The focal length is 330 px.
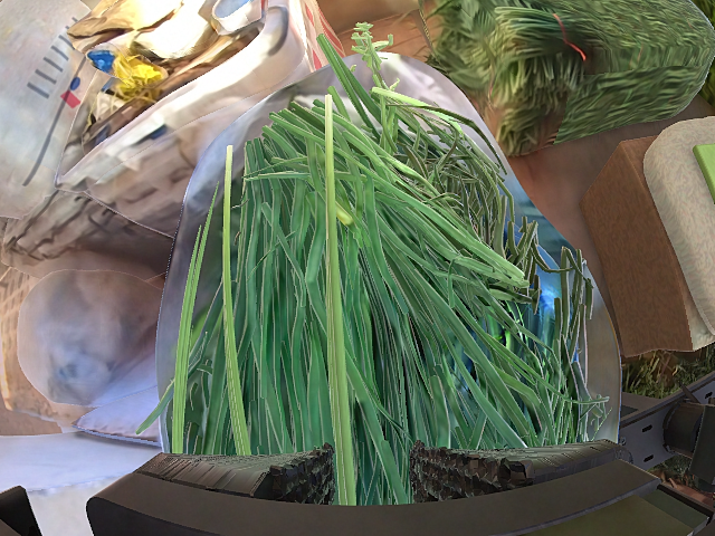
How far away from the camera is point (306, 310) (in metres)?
0.226

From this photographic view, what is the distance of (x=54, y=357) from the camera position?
1.644 ft

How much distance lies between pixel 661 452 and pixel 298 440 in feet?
1.365

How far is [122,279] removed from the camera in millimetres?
692

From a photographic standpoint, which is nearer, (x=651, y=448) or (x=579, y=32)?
(x=651, y=448)

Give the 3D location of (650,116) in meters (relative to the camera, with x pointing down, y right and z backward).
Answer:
(-0.412, 0.797, -0.584)

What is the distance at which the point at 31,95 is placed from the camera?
0.352m

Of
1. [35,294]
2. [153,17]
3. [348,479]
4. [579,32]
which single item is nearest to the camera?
[348,479]

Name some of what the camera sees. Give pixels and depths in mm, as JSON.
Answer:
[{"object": "light-green stalk", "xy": [178, 400], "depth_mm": 192}, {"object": "brown box", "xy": [647, 314], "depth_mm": 431}]

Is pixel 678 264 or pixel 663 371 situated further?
pixel 663 371

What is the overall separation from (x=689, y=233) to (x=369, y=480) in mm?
512

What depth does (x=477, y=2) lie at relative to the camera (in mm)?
503

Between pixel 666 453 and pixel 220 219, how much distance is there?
0.606 meters

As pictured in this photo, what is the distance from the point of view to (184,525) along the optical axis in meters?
0.023

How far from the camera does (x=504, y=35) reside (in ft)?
1.498

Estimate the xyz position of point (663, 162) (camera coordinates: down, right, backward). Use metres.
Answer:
(-0.158, 0.458, -0.330)

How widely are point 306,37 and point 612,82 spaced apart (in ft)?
2.035

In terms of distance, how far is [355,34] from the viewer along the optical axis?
231 mm
